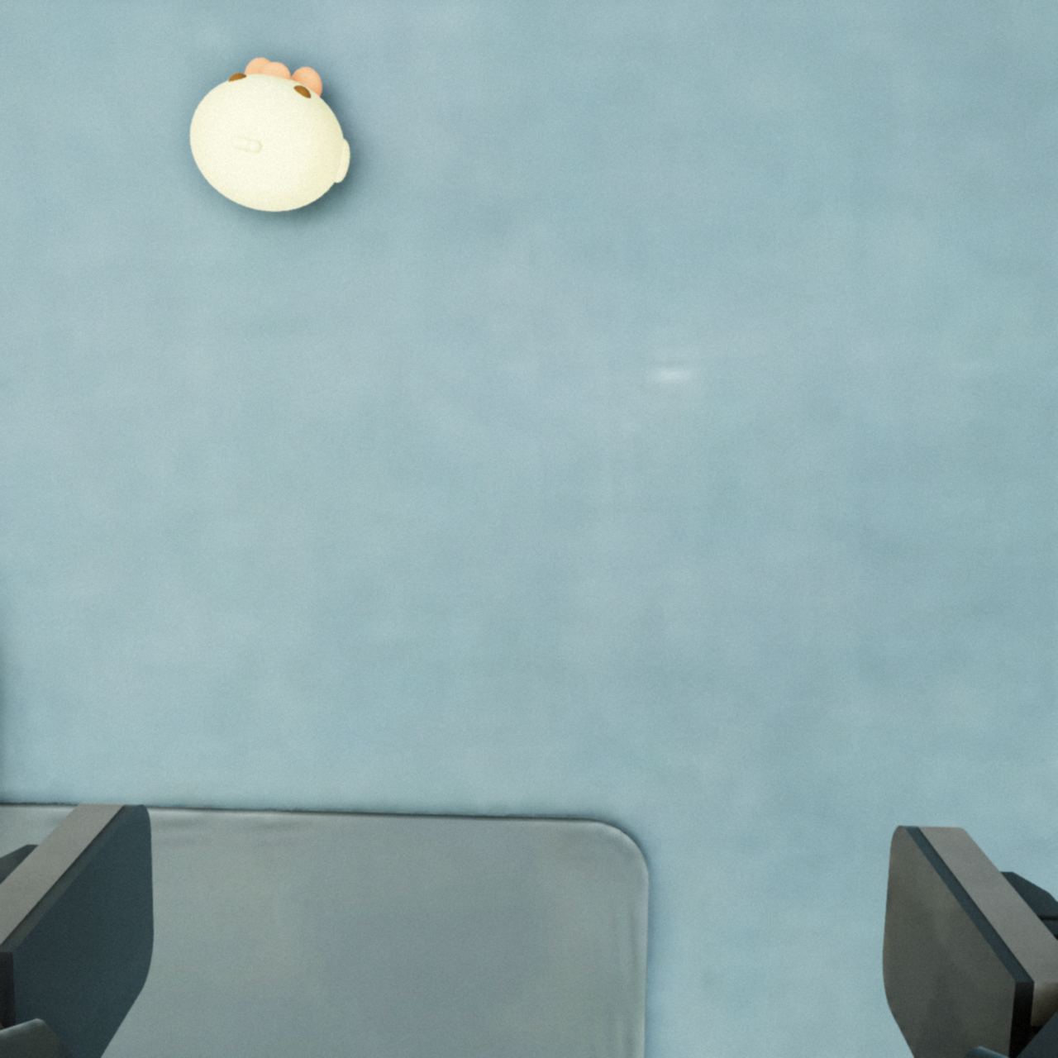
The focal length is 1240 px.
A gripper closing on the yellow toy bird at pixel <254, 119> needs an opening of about 3.2 cm.
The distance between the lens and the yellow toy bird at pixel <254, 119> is 26.8 cm.
